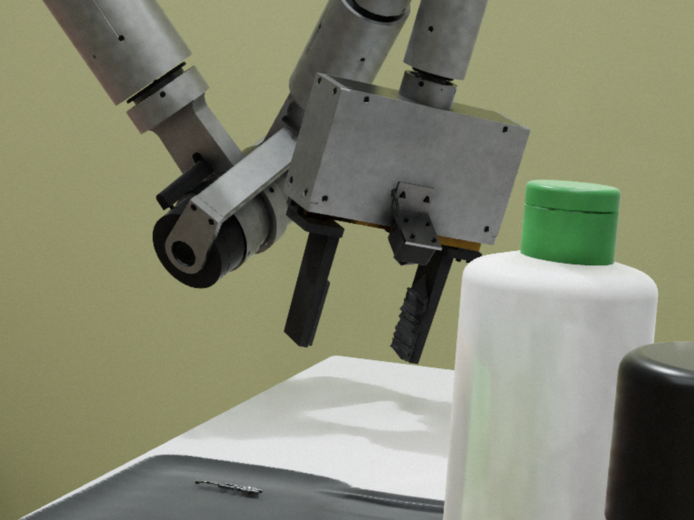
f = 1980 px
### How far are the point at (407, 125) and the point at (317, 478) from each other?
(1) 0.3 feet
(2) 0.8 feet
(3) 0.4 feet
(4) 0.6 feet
2

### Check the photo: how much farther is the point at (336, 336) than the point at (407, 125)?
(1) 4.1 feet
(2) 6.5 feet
1

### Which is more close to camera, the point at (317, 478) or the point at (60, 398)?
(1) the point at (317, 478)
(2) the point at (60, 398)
1

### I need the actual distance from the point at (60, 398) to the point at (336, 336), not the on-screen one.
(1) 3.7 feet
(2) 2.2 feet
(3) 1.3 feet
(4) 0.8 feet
3

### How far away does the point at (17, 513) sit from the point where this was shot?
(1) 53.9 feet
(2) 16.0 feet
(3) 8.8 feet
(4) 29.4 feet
3

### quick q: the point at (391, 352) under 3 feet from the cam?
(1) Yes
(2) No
2

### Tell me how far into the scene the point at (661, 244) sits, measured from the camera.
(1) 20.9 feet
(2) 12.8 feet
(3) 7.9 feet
3

